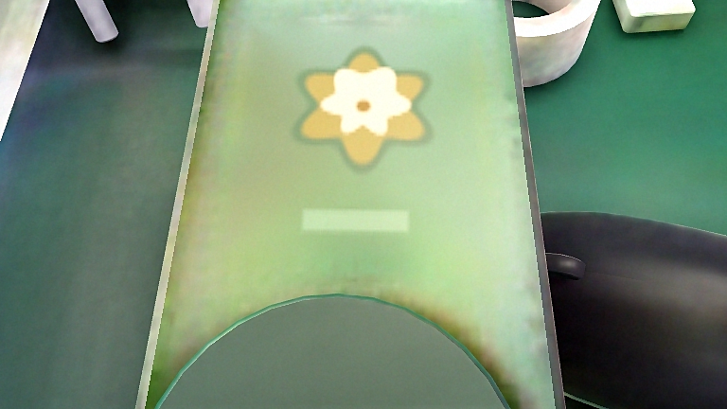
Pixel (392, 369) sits 97 millimetres from the camera.
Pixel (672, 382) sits 137 millimetres from the camera.
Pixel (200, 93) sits 127 millimetres from the camera.
